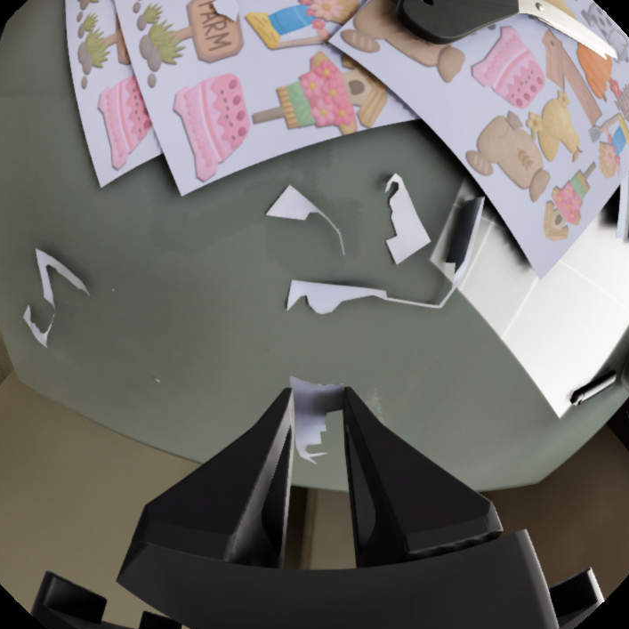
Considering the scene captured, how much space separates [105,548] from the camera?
0.43m

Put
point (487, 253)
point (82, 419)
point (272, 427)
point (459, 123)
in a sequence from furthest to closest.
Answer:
point (82, 419), point (487, 253), point (459, 123), point (272, 427)

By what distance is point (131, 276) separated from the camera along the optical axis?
15.0 centimetres

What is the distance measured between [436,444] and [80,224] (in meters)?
0.34

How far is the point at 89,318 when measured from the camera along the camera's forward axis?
16.6cm

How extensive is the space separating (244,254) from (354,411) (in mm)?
100

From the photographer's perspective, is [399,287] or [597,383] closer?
[399,287]

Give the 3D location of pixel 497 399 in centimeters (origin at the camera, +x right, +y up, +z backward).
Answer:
(16.6, -7.8, -21.6)

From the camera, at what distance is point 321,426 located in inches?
4.54

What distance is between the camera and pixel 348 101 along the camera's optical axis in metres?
0.10

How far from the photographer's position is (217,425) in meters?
0.22

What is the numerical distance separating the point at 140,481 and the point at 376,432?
0.91 m

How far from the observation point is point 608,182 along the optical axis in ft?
0.34

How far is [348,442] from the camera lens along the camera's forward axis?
9.6 cm

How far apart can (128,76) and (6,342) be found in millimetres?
304

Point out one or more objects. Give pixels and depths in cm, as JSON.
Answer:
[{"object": "white paper scrap", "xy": [318, 293], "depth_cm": 15.6}, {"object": "black handled scissors", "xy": [453, 21], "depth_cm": 6.6}]

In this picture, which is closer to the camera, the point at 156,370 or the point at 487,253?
the point at 487,253

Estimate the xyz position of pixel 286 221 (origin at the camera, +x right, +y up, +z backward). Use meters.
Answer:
(-0.014, 0.046, -0.137)
